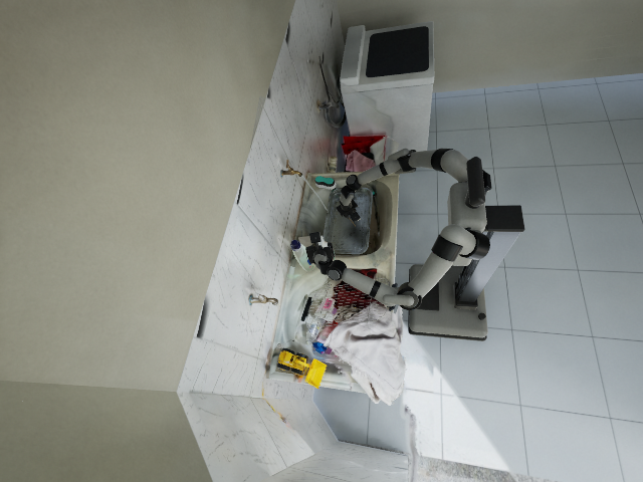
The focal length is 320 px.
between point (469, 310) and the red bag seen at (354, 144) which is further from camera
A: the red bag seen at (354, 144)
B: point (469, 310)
A

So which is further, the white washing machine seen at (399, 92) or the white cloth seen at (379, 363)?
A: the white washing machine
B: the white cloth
A

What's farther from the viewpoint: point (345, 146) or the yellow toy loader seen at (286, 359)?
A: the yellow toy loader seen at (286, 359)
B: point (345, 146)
B

